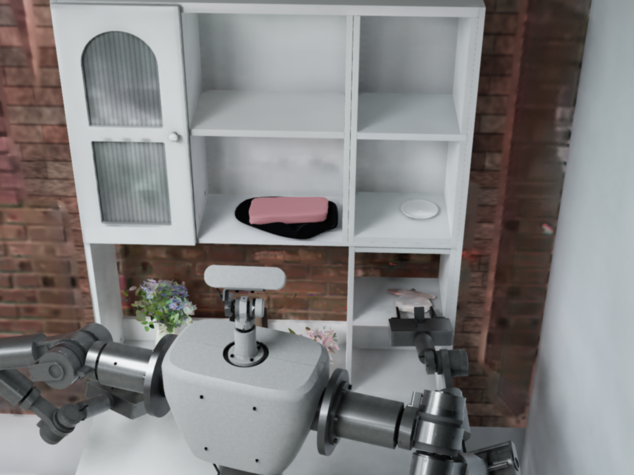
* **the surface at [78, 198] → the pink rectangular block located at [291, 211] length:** 0.56 m.
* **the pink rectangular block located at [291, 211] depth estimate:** 2.69 m.
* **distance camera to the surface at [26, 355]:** 2.23 m.
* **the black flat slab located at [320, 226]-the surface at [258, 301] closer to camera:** The surface at [258, 301].
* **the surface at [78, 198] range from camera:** 2.57 m.
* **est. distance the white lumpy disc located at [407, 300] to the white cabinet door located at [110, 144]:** 0.94 m.
